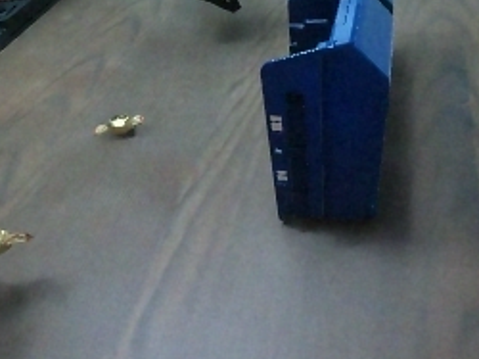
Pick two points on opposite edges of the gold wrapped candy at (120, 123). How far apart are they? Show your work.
True span: about 5.9 cm
Edge pixels: (94, 129), (145, 119)
Span in pixels = sqrt((145 - 94)^2 + (129 - 119)^2) = 52 px
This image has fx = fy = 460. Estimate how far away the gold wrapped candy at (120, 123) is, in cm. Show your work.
Depth = focal length * true span / span in pixels = 460 * 5.9 / 52 = 52.2 cm
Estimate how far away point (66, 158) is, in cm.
48.9
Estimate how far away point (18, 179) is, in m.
0.473
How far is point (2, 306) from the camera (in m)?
0.366
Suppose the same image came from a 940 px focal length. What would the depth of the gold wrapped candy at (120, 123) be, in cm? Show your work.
Depth = focal length * true span / span in pixels = 940 * 5.9 / 52 = 106.7 cm
